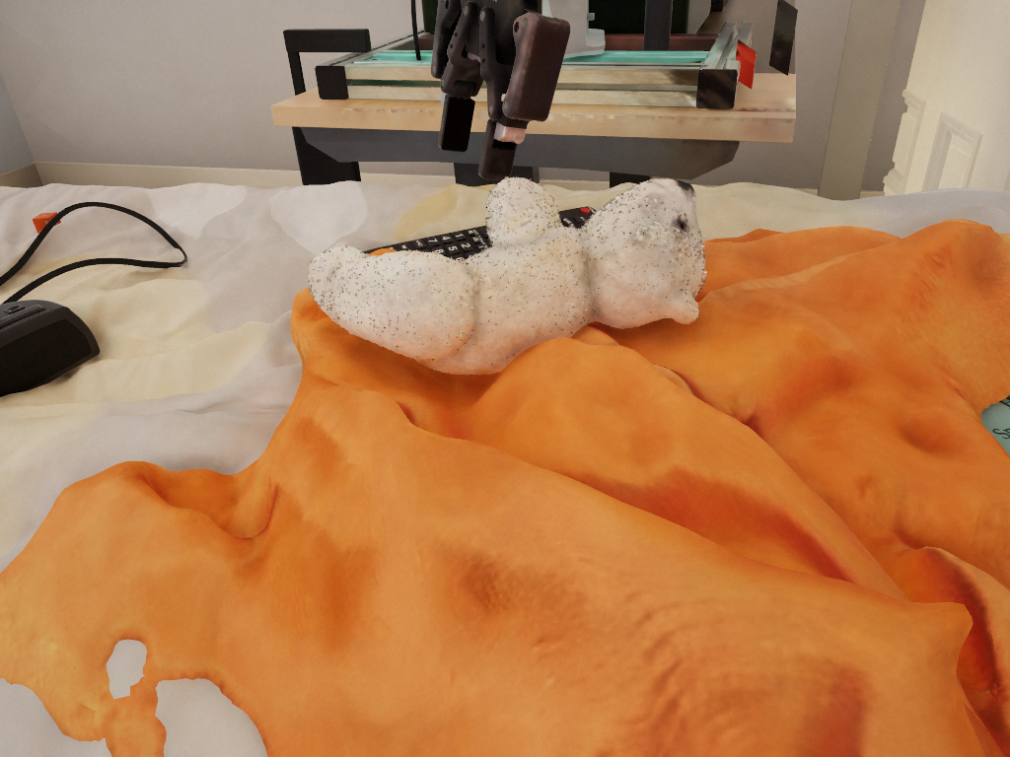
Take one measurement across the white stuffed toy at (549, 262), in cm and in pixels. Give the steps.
True span ≈ 17.7 cm
Edges: (330, 318), (700, 224)
Span in pixels = √((700 − 330)² + (318 − 224)²) = 382 px
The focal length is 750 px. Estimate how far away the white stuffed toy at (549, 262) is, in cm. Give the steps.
Depth = focal length × true span ÷ span in pixels = 750 × 17.7 ÷ 382 = 34.8 cm
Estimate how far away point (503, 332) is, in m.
0.336
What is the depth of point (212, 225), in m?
0.677
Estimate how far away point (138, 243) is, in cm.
66.3
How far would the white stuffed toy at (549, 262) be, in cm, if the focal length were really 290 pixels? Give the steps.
Depth = focal length × true span ÷ span in pixels = 290 × 17.7 ÷ 382 = 13.4 cm
